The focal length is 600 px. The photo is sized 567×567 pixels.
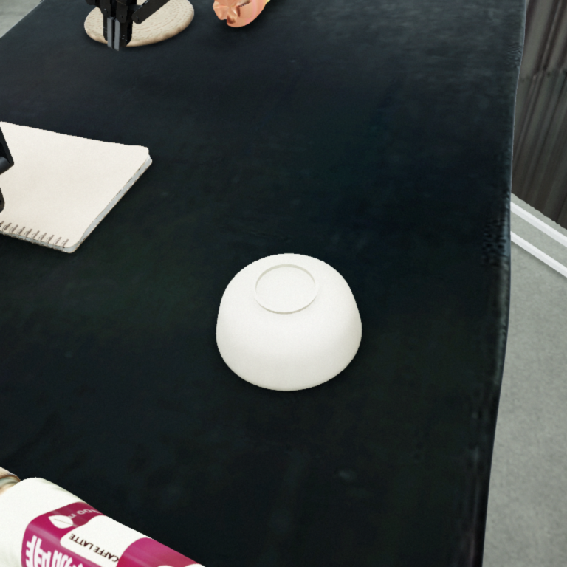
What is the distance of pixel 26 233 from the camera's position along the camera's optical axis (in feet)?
1.865

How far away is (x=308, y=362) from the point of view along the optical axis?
43.6 centimetres

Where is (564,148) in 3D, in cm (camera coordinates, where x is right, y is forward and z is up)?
(60.1, 128.7, 28.9)

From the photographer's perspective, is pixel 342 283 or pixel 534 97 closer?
pixel 342 283

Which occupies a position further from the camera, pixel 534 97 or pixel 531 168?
pixel 531 168

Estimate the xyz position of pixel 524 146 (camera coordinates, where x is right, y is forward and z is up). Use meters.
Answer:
(0.549, 1.368, 0.312)

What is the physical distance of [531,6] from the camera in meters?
1.188

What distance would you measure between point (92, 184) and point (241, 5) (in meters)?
0.356

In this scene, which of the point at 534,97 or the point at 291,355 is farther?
the point at 534,97

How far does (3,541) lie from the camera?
341 mm

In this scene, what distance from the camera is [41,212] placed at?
591mm

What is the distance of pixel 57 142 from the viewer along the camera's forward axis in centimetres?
66.8

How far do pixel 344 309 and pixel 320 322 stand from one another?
25 millimetres

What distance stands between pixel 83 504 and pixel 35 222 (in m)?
0.315

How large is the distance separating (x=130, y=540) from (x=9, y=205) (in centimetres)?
39.1

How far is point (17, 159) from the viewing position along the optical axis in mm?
651

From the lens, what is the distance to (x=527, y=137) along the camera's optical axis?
1.350 meters

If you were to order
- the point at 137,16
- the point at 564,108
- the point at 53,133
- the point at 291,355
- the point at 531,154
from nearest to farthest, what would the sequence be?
the point at 291,355, the point at 137,16, the point at 53,133, the point at 564,108, the point at 531,154

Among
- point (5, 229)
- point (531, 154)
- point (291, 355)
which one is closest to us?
point (291, 355)

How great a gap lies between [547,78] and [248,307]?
1071 mm

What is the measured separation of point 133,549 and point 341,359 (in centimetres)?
19.6

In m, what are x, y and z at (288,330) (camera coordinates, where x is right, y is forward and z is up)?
(0.003, 0.431, -0.034)

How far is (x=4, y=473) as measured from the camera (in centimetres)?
37.9
